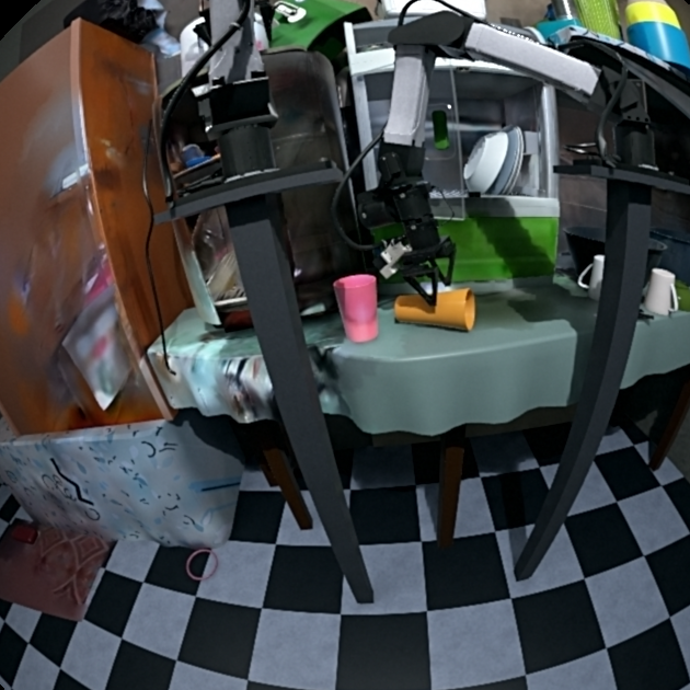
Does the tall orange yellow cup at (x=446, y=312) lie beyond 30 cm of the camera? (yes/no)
yes

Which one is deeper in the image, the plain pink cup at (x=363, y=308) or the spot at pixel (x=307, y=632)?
Looks like the spot at pixel (x=307, y=632).

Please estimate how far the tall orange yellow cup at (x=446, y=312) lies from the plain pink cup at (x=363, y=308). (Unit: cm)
I'd say 14.9 cm.

